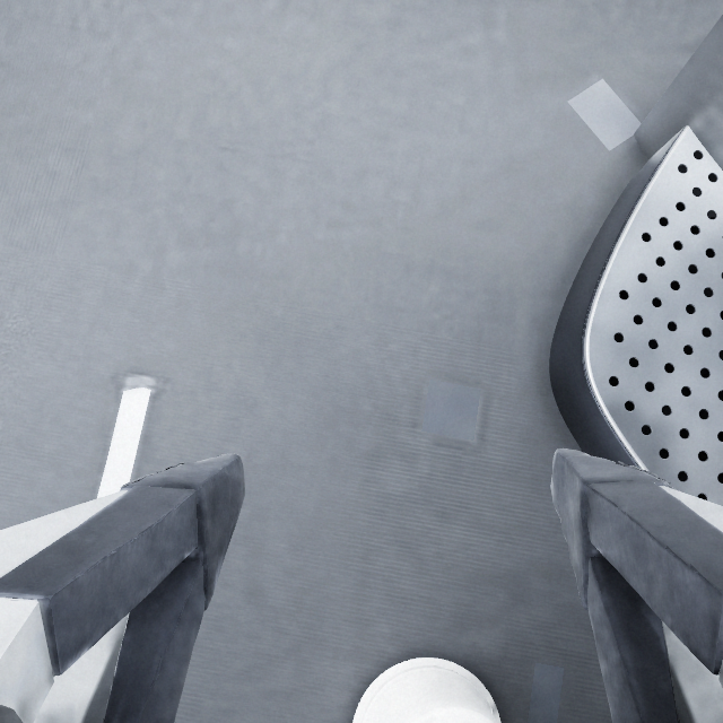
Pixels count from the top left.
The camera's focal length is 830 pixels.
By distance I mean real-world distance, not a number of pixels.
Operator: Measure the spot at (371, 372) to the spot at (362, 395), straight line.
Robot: 0.009m
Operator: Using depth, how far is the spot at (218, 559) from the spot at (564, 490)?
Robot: 0.064m
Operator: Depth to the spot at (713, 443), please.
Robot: 0.267m
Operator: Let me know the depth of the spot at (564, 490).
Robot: 0.151m
